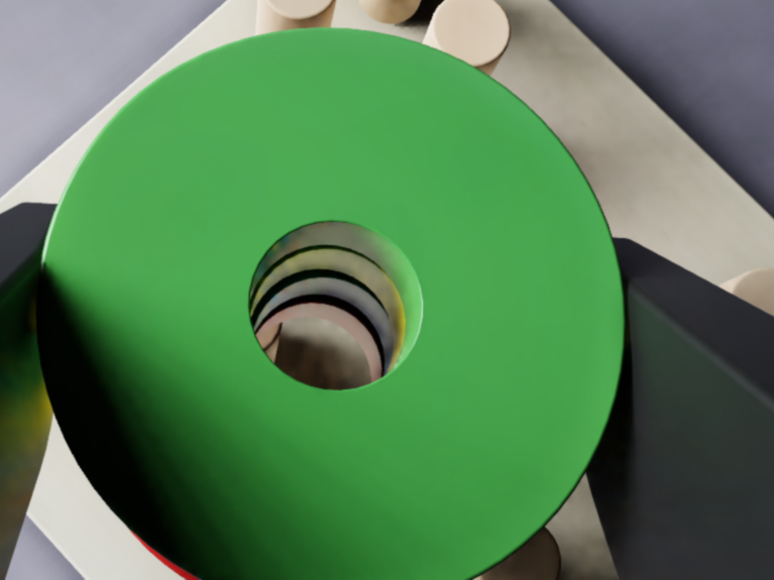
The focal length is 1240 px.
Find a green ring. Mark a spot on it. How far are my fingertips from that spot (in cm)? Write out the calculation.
Where the fingertips would meet: at (297, 276), depth ≈ 11.0 cm
Green ring: at (175, 279), depth ≈ 9.2 cm
Forward = object depth - fingertip depth = 9.2 - 11.0 = -1.8 cm
Right of the fingertips ≈ -0.9 cm
Down from the fingertips ≈ 0.0 cm
Distance = √(forward² + right² + down²) = √((-1.8)² + (-0.9)² + 0.0²) = 2.0 cm
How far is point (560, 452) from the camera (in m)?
0.092
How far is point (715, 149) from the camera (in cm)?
19.8
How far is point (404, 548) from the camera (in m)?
0.089
